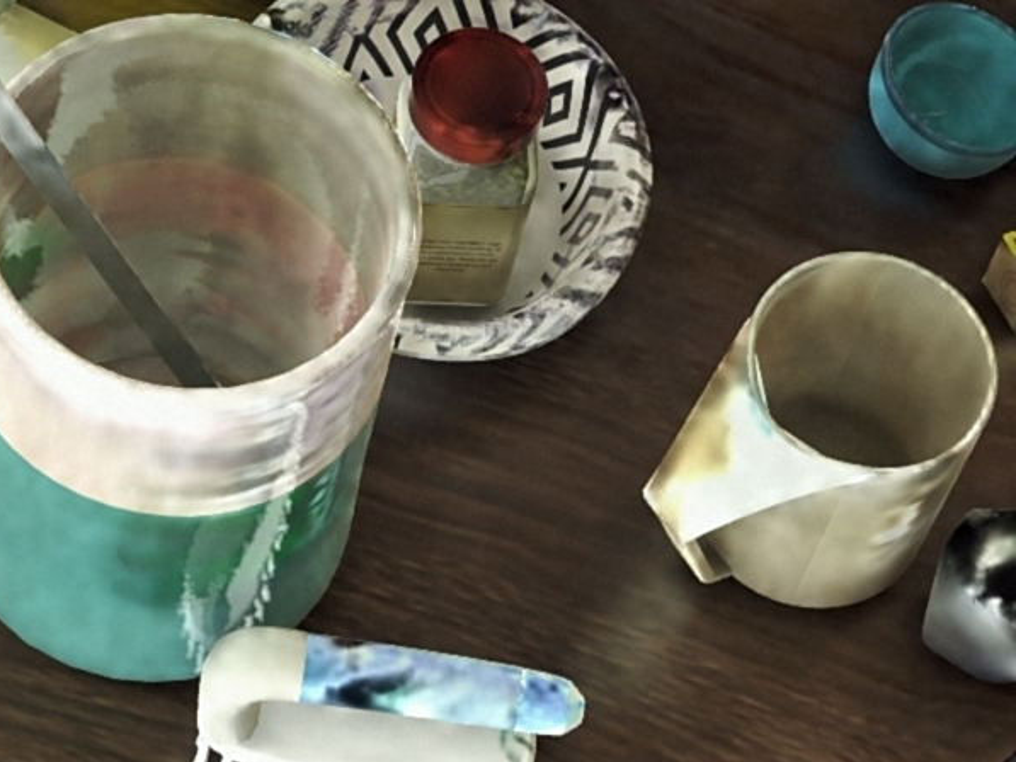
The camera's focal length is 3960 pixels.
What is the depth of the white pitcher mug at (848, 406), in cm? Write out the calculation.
Physical size ≈ 12.1 cm
Opposite edges: (742, 583), (931, 272)
Size in pixels = √((931 - 742)² + (583 - 272)²) = 364 px
Distance from the camera = focal length · physical size / size in pixels = 3960 · 12.1 / 364 = 131.6 cm
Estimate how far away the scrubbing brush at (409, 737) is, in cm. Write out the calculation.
Physical size ≈ 10.8 cm
Opposite edges: (199, 704), (534, 758)
Size in pixels = √((534 - 199)² + (758 - 704)²) = 339 px
Distance from the camera = focal length · physical size / size in pixels = 3960 · 10.8 / 339 = 126.2 cm
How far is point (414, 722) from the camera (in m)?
1.234
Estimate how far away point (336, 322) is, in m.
1.227
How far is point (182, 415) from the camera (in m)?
1.091
